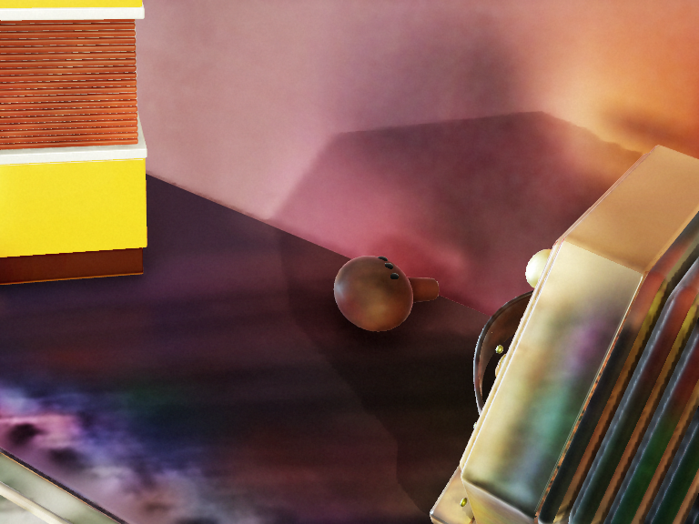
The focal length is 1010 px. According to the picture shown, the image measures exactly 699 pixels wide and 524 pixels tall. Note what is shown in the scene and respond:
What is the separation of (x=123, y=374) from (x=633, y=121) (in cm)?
27.8

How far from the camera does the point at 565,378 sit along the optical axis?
34.6cm

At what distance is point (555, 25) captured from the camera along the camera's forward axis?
482mm

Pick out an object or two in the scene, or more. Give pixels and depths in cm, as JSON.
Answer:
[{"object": "brown ocarina", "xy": [371, 307], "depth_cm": 52.7}, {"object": "piano", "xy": [68, 506], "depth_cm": 43.4}]

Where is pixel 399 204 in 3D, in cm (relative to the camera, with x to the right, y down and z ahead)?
(2.8, -3.3, 58.2)

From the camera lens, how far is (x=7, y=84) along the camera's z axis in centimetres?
48.5

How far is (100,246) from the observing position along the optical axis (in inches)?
21.63

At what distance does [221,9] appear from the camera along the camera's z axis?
579mm

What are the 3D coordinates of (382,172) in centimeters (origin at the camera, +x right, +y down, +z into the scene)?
(1.9, -5.1, 57.7)

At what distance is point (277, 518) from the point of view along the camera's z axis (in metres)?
0.440

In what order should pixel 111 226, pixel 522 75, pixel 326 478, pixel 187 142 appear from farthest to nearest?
pixel 187 142 → pixel 111 226 → pixel 522 75 → pixel 326 478

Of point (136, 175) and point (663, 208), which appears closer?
point (663, 208)

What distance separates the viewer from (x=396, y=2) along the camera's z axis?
0.519 metres

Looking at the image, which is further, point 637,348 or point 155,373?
point 155,373

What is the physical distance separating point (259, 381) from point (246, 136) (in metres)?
0.174

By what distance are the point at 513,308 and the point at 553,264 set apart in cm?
12.3

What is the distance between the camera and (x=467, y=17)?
0.503 meters

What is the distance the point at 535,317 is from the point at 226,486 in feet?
0.579
